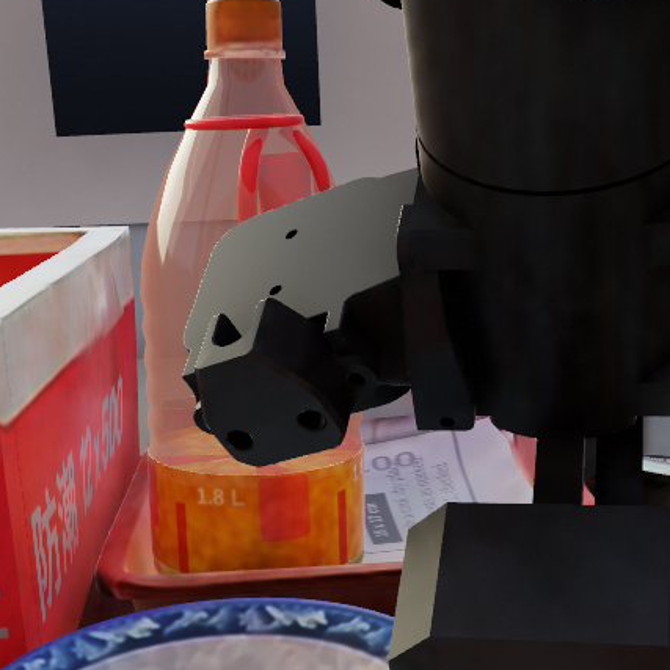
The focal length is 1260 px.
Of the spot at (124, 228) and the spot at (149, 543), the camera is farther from the spot at (124, 228).
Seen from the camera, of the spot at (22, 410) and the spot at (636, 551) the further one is the spot at (22, 410).
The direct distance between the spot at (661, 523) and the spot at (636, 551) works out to 9mm.
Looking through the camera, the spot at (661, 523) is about 243mm away.
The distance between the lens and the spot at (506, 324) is 258mm.
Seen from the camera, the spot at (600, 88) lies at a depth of 220mm.
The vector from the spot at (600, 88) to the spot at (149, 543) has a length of 518mm.
